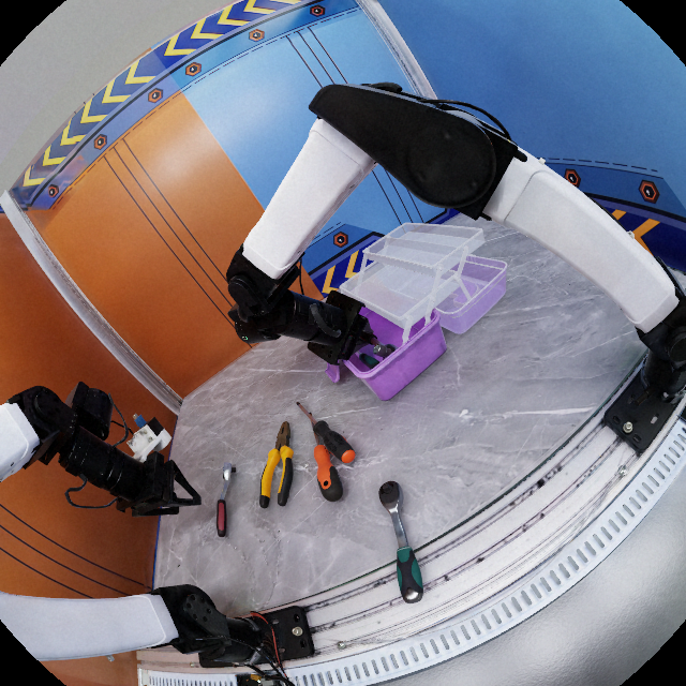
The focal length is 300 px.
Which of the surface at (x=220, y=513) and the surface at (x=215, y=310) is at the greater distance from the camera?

the surface at (x=215, y=310)

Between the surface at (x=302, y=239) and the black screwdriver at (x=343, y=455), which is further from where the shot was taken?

the black screwdriver at (x=343, y=455)

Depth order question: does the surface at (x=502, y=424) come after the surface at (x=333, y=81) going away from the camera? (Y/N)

N

